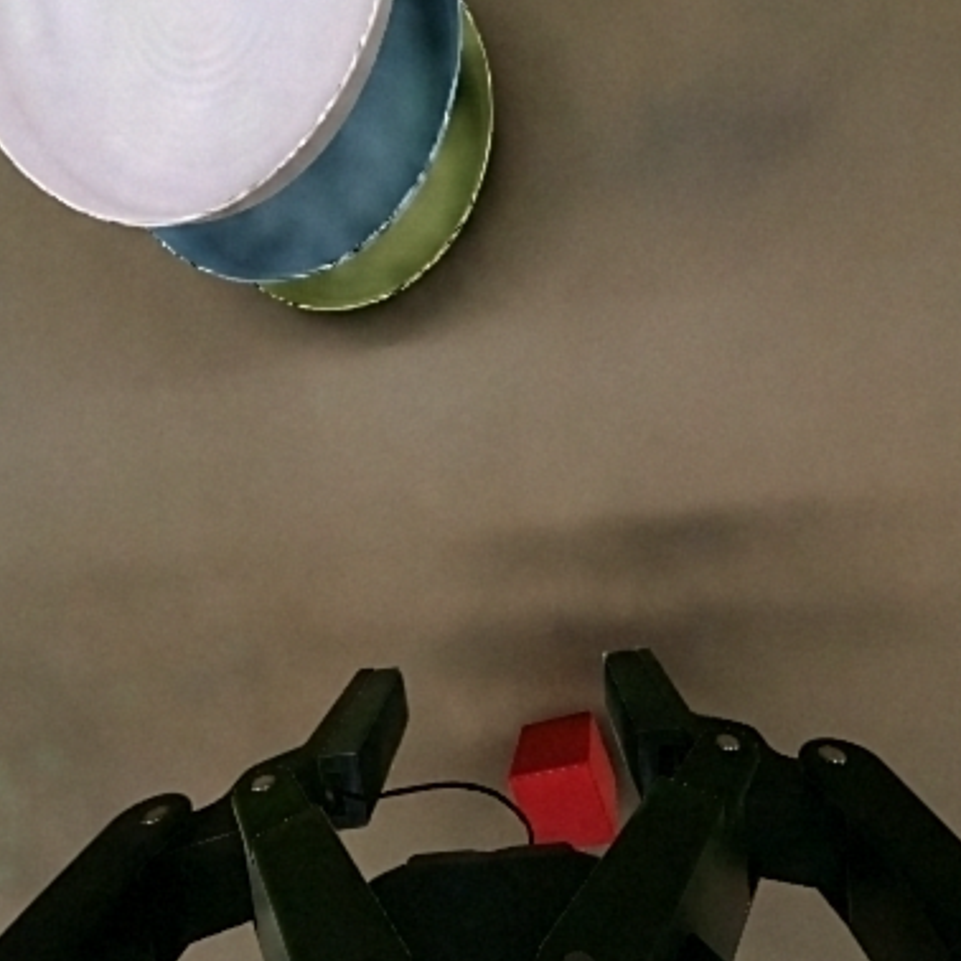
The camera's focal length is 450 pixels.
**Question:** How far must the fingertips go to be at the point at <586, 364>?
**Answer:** 17.6 cm.

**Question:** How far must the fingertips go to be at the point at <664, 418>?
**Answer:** 16.8 cm.

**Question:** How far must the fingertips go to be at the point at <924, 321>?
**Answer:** 26.7 cm.

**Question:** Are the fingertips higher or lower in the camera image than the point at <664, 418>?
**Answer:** Lower.

